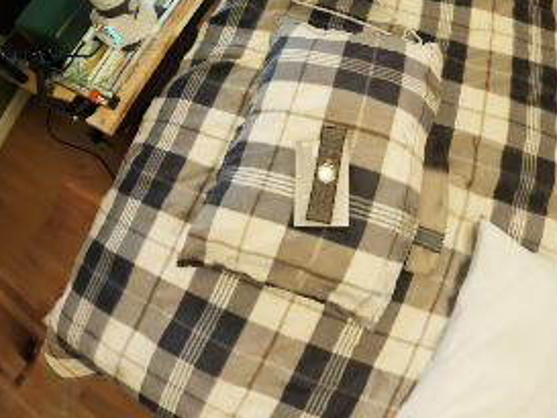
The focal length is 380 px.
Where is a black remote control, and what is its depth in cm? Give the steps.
Pixel: (323, 186)
Edge pixels: (318, 221), (334, 126)
Apparent size = sqrt((334 - 318)**2 + (221 - 126)**2) = 96 px
Physical size ~ 18.5 cm
Depth = focal length * physical size / apparent size = 380 * 18.5 / 96 = 73.2 cm
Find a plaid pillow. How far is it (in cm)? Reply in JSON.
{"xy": [382, 76], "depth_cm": 77.3}
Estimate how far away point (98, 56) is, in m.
1.067
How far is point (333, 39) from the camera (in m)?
0.855
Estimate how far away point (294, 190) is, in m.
0.749
